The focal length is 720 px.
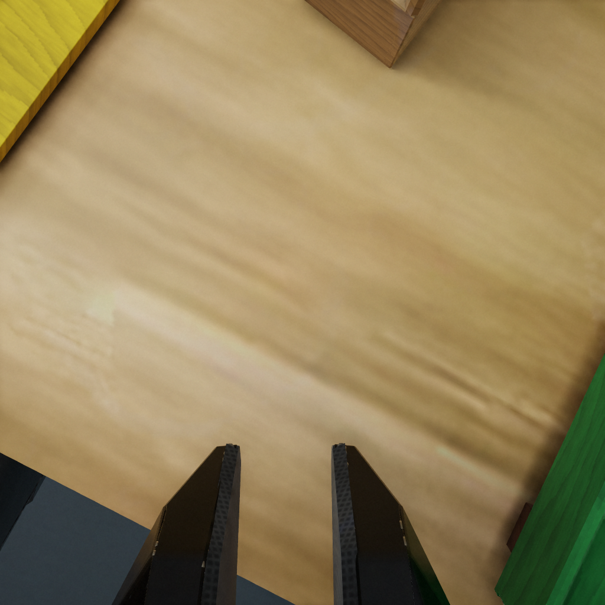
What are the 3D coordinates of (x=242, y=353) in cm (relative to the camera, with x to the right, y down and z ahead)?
(-1.5, 1.2, 17.5)

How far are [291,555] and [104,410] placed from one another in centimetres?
5.9

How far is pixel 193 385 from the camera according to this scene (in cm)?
17.6

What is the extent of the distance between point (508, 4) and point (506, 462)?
4.27 inches

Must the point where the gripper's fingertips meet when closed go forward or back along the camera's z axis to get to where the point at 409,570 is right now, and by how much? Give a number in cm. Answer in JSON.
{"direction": "back", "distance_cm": 3.2}

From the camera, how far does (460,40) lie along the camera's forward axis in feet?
0.547

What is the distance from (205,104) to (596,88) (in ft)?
0.299

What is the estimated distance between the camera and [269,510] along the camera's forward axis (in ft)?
0.586

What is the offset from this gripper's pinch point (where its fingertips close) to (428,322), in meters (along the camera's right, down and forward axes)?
(0.033, -0.021, 0.048)

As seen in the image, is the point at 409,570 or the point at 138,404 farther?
the point at 138,404

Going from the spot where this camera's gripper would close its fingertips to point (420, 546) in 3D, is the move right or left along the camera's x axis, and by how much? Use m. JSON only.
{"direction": "right", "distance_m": 0.019}

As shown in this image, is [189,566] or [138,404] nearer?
[189,566]

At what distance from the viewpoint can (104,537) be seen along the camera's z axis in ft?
2.875

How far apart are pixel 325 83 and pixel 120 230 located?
0.060 metres

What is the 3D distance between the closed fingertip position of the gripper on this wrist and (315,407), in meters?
0.051

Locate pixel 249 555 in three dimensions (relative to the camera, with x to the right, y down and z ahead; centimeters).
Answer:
(-1.3, 6.3, 18.0)

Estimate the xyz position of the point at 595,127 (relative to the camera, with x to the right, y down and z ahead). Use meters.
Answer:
(0.068, -0.041, 0.168)

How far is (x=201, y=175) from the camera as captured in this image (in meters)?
0.170

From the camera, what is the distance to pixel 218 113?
0.169m

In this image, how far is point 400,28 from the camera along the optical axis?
136mm

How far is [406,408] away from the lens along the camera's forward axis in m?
0.176

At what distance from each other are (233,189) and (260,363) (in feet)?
0.138

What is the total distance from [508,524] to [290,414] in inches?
2.38

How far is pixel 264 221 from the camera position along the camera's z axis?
0.562 ft

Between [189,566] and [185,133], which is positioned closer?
[189,566]
